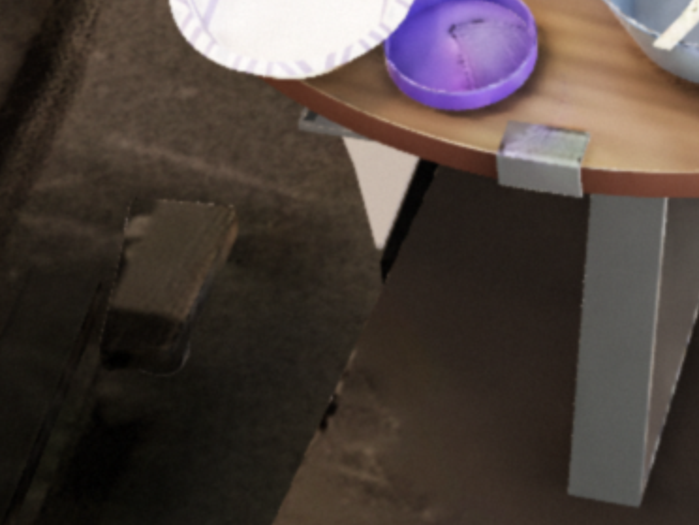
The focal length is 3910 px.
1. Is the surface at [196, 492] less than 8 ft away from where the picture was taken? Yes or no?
No
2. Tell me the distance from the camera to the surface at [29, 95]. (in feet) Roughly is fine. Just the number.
13
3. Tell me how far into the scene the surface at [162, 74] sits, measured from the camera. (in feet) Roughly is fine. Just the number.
13
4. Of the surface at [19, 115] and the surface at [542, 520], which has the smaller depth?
surface at [542, 520]
